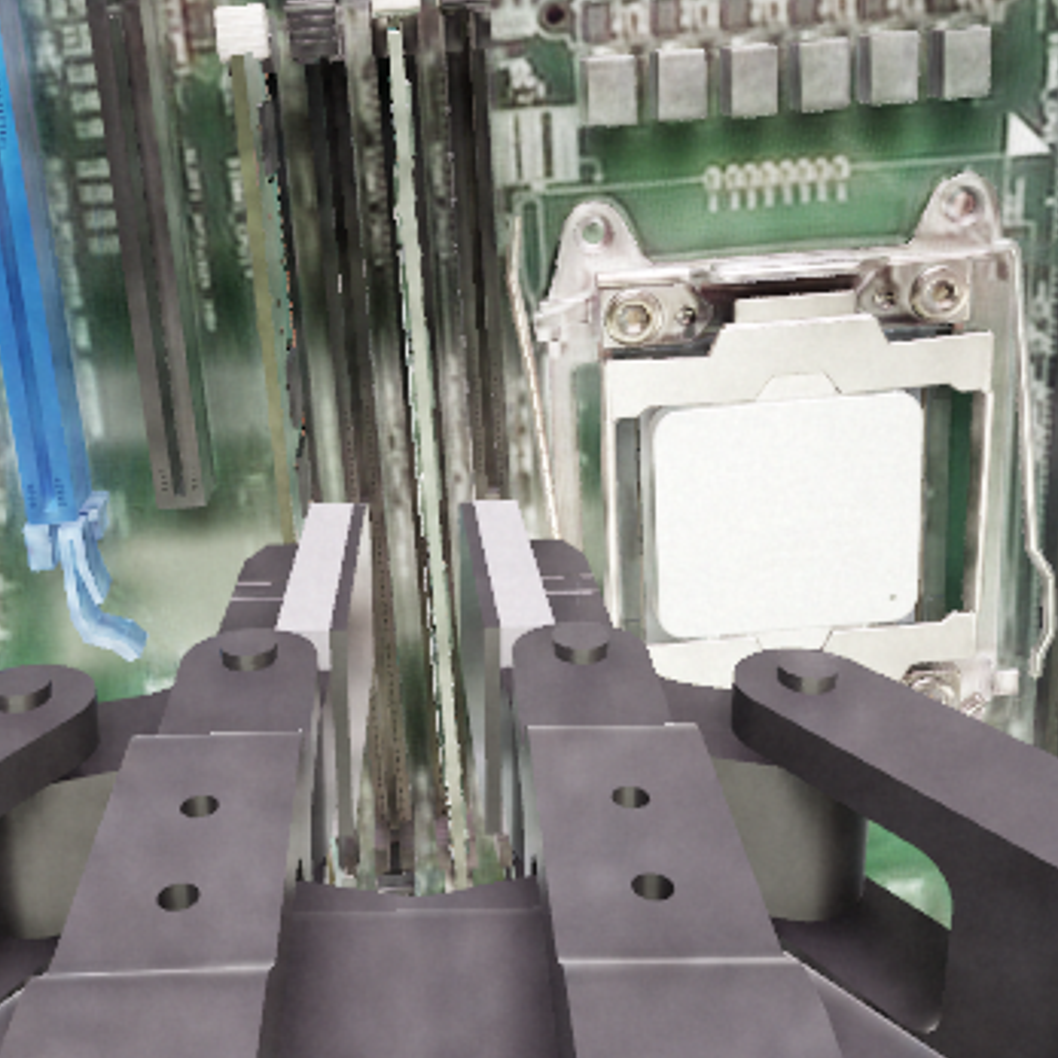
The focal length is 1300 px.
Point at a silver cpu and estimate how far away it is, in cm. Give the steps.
Location: (791, 504)
Edges: (640, 510), (920, 510)
Apparent size = 920 - 640 = 280 px
Physical size ≈ 4.4 cm
Distance = focal length · physical size / apparent size = 1300 · 4.4 / 280 = 20.4 cm
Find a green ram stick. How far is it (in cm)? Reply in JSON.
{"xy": [431, 507], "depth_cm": 17.7}
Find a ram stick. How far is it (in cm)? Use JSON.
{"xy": [266, 218], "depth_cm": 17.4}
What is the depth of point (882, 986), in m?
0.10
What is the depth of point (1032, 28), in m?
0.19
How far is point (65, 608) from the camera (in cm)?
21.5
